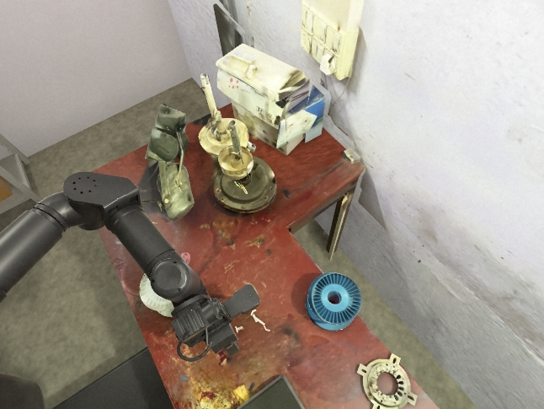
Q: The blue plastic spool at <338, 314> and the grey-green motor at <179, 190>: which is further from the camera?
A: the grey-green motor
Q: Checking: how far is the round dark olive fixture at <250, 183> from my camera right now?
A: 1.05 m
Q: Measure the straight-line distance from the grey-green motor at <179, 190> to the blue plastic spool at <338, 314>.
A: 0.58 m
